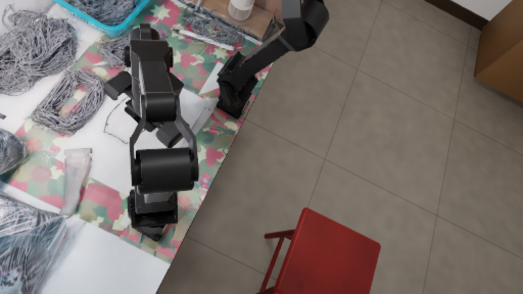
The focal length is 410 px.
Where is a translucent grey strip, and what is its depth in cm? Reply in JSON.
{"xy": [82, 169], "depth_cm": 85.9}
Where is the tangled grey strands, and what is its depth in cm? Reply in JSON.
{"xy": [209, 27], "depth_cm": 110.8}
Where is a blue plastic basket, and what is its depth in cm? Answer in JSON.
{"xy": [93, 21], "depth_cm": 94.5}
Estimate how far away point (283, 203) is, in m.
1.763
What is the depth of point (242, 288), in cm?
157.1
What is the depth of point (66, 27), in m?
0.964
